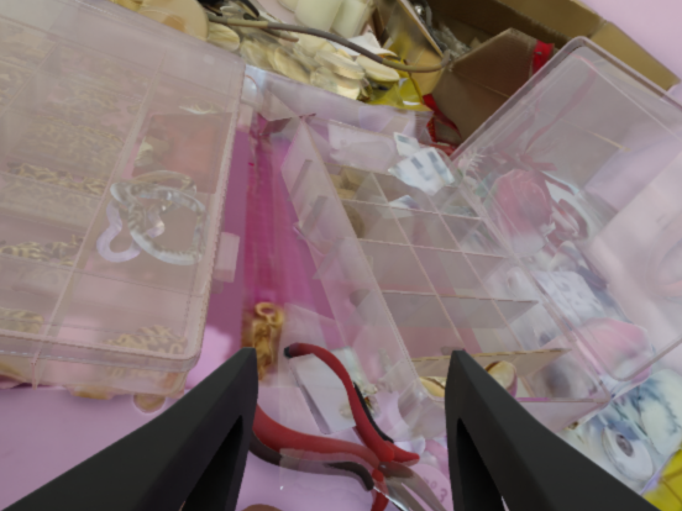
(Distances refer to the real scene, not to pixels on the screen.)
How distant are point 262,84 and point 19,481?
1.151 feet

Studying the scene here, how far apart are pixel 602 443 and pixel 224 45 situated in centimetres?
43.8

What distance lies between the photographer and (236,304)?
0.30 m

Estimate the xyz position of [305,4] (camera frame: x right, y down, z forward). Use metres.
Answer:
(-0.041, -0.303, 0.600)

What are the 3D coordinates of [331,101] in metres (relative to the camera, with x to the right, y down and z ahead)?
(-0.008, -0.145, 0.468)

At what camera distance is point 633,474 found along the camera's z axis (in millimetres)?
329

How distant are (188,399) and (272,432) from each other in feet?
0.55

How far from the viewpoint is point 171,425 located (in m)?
0.08

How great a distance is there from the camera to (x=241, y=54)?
46.2 cm

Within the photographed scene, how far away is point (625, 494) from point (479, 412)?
0.092 feet

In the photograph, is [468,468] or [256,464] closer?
[468,468]

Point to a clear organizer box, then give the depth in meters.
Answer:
(59, 110), 0.290 meters

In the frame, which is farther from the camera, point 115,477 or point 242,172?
point 242,172

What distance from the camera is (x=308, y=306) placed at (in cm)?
31.9

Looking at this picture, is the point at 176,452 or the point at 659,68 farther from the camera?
the point at 659,68

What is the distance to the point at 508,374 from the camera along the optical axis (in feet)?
0.97

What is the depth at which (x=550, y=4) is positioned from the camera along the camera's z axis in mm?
634

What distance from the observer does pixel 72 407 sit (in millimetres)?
225
